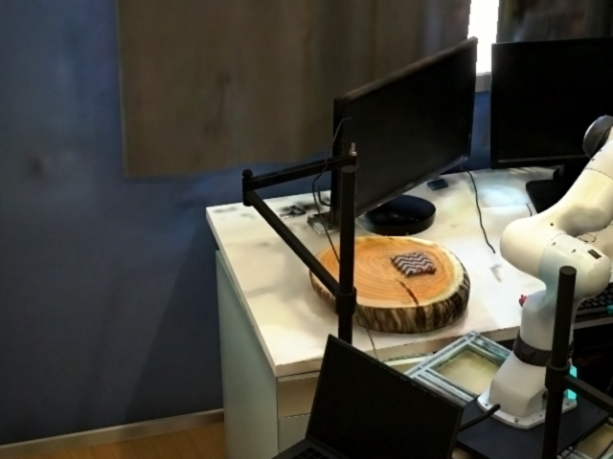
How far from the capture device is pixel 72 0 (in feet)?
12.913

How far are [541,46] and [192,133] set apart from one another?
3.004ft

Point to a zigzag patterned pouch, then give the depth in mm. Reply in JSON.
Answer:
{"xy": [412, 263], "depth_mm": 3893}

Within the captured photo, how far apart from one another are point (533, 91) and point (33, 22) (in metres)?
1.276

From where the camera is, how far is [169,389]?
4601 millimetres

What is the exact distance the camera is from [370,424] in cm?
311.3

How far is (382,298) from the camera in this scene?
3779 mm

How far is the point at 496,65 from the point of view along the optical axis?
4117mm

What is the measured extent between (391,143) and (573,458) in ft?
3.485

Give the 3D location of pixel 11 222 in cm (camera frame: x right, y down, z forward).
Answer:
(-76.2, -1.9, 419.5)

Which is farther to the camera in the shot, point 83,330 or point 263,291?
point 83,330

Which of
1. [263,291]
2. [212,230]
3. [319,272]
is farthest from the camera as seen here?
[212,230]

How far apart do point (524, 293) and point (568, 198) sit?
625 millimetres

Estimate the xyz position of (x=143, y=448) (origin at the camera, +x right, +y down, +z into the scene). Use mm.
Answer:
(-464, 622, 4605)

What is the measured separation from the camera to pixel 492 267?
4.053 metres

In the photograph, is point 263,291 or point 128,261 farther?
point 128,261

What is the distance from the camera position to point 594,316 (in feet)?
12.602

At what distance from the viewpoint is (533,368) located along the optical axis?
3424 mm
